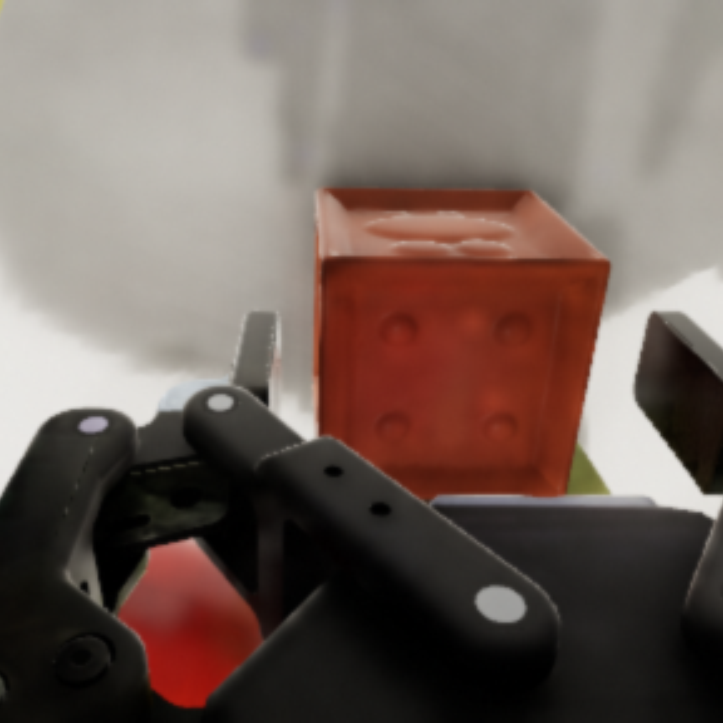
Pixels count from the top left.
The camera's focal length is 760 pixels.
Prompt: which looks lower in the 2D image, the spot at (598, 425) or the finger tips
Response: The spot at (598, 425) is lower in the 2D image.

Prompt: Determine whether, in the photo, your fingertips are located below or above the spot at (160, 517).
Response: The fingertips appear above the spot at (160, 517) in the photo.

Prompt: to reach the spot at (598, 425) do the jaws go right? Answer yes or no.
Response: Yes.

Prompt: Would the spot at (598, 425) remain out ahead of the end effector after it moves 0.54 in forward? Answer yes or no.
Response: Yes.

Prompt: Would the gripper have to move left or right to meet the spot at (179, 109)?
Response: I'd say left.

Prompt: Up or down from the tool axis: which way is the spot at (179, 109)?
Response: The gripper should go up.

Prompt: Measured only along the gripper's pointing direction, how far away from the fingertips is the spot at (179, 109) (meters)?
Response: I'd say 0.027 m.

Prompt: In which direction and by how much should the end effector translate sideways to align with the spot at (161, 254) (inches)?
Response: About 2.7 in left.

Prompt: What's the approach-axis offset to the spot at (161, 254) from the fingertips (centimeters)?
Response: About 2.6 cm along the axis.

